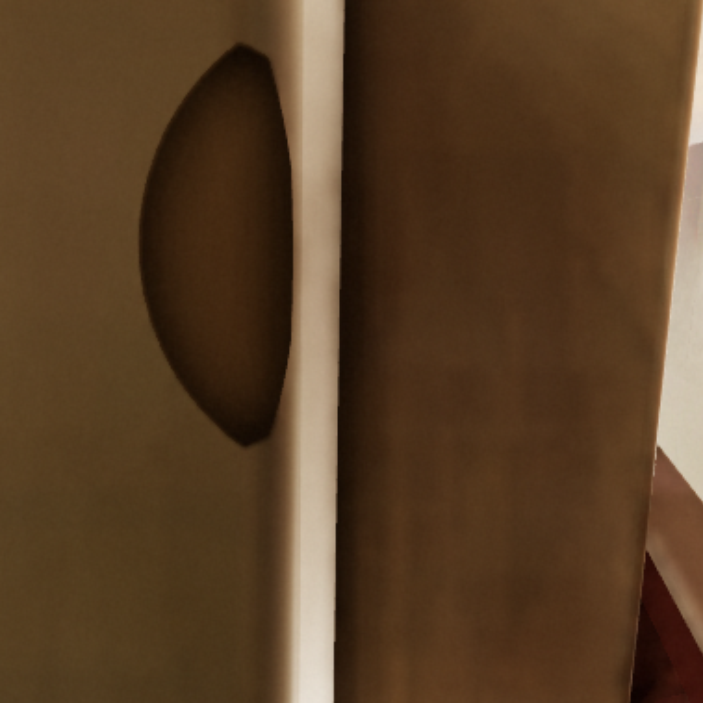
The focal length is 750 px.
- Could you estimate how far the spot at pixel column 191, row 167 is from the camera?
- roughly 3.6 cm
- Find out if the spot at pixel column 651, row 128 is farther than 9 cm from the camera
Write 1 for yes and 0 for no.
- 0
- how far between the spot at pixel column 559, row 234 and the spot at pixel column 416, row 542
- roughly 1.6 cm
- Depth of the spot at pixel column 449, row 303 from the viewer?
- roughly 3.6 cm
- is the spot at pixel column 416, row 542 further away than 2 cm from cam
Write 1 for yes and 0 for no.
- 1
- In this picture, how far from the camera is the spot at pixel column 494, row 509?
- roughly 3.7 cm
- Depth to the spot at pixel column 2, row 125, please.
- roughly 1.7 cm
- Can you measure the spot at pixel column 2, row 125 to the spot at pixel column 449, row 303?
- roughly 2.3 cm
